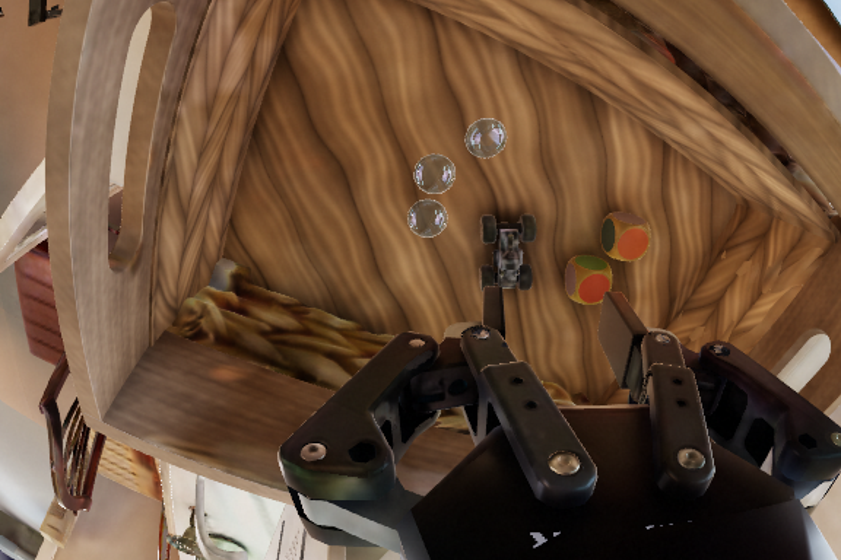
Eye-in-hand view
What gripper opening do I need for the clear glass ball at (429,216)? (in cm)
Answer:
I'd put it at 1.7 cm.
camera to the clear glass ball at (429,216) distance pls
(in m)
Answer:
Depth: 0.186 m.
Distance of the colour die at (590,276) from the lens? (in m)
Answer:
0.198 m, roughly.
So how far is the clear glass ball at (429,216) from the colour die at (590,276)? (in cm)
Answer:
It comes to 8.1 cm.
